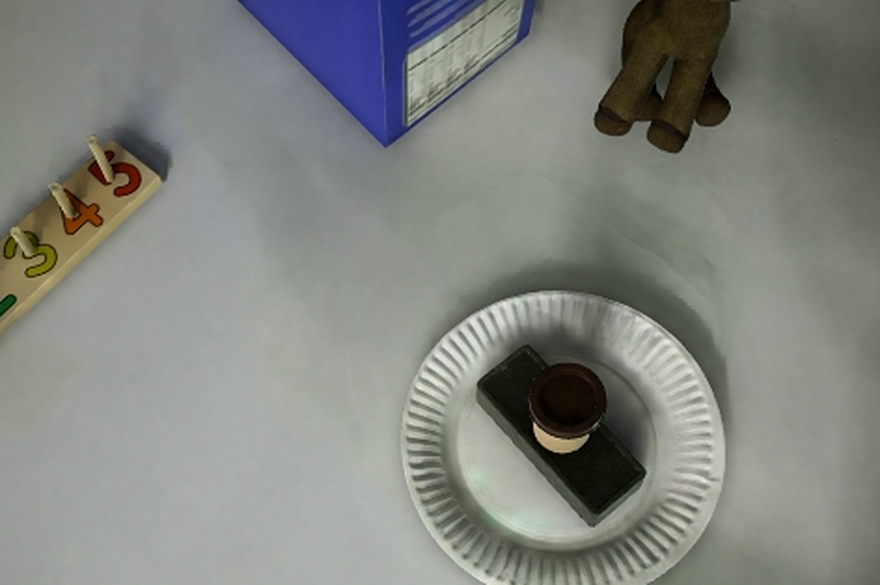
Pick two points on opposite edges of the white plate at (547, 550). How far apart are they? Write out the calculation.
Actual span ≈ 22.4 cm
Edges: (401, 448), (725, 448)
Span in pixels = 725 - 401 = 324 px
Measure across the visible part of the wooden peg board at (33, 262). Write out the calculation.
Actual span ≈ 5.2 cm
Edges: (5, 234), (55, 283)
Span in pixels = √((55 - 5)² + (283 - 234)²) = 70 px
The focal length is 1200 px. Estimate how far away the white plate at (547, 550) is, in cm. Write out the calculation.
Distance = focal length × actual span / span in pixels = 1200 × 22.4 / 324 = 83.0 cm
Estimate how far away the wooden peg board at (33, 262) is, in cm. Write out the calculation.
Distance = focal length × actual span / span in pixels = 1200 × 5.2 / 70 = 89.1 cm
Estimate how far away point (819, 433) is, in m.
0.863
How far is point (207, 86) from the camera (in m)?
0.942
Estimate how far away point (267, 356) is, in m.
0.863
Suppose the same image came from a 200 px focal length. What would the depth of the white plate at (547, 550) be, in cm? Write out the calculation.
Distance = focal length × actual span / span in pixels = 200 × 22.4 / 324 = 13.8 cm
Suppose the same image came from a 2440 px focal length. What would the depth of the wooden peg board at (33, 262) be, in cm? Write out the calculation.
Distance = focal length × actual span / span in pixels = 2440 × 5.2 / 70 = 181.3 cm
